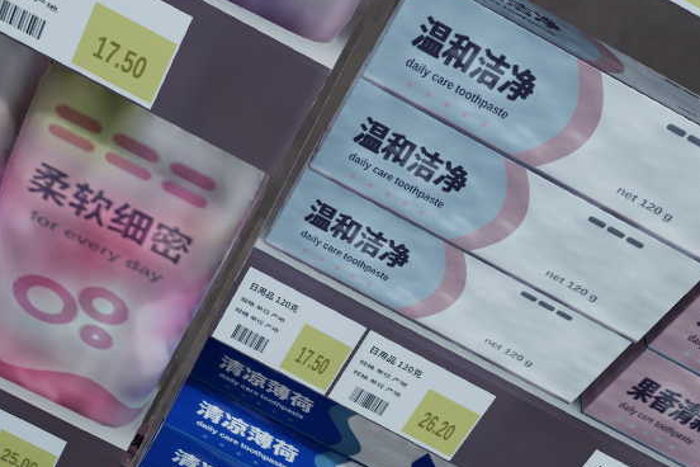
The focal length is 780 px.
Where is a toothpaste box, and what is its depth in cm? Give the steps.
Position in the image: (400, 166)
Endpoints: (339, 106), (660, 318)
Span in the image = sqrt((660 - 339)**2 + (318 - 106)**2) = 385 px
Physical span ~ 17.0 cm
Distance = focal length * physical span / span in the image = 780 * 17.0 / 385 = 34.4 cm
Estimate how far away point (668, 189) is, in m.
0.315
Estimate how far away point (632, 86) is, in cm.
30.0
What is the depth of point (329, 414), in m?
0.500
